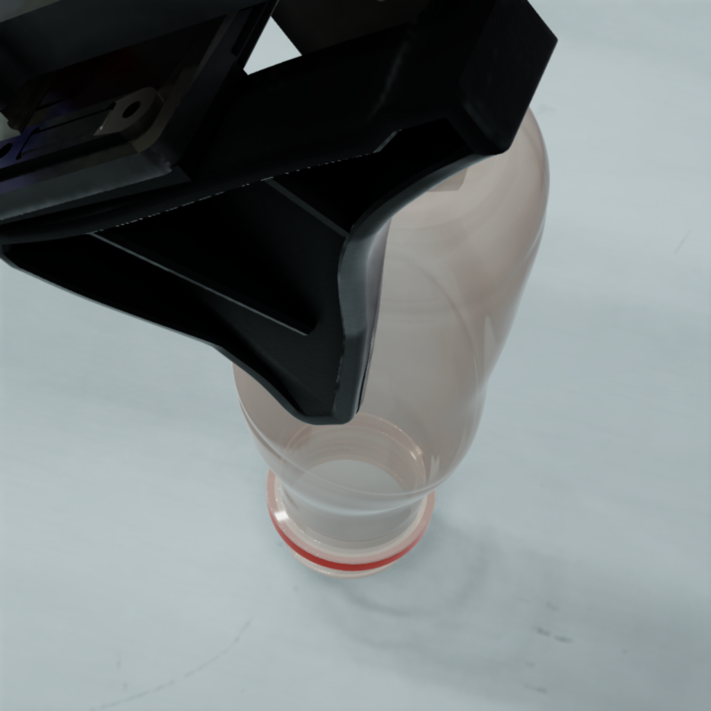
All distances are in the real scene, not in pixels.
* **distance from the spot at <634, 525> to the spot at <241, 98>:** 22.7 cm.
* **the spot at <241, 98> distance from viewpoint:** 25.1 cm.
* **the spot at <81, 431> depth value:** 45.8 cm.
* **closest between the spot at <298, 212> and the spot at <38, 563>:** The spot at <298, 212>.
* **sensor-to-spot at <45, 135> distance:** 26.6 cm.
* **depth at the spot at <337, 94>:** 23.3 cm.
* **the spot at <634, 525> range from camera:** 44.6 cm.
